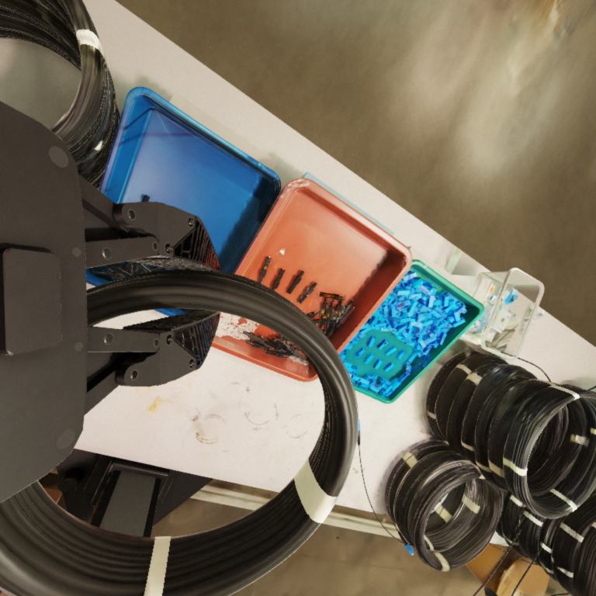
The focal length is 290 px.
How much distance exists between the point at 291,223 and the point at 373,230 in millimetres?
141

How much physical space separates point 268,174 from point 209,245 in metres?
0.296

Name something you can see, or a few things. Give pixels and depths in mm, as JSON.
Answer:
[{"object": "ring", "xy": [236, 549], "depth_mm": 222}, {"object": "black cable coil", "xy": [490, 513], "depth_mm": 746}, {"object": "red tray", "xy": [342, 268], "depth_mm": 556}, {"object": "clear plastic box", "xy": [506, 320], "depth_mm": 644}]

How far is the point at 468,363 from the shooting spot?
72.6 centimetres

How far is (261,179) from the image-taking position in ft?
1.513

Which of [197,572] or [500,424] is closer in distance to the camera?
[197,572]

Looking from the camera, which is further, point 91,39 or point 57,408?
point 91,39

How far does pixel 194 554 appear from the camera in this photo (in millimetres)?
225

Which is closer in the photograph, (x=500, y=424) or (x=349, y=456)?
(x=349, y=456)

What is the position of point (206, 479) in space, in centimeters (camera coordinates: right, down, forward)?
(-34.4, 68.0, 106.6)

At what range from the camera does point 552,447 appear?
2.238 ft

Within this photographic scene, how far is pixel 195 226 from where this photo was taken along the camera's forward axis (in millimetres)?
152

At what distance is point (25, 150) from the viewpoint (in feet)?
0.196

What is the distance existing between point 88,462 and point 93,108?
1061mm

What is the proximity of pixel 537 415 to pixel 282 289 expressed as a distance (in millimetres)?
539

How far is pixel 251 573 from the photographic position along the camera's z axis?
0.210 m

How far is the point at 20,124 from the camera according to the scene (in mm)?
59

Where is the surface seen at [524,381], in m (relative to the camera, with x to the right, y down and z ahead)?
(0.488, 0.179, 0.613)
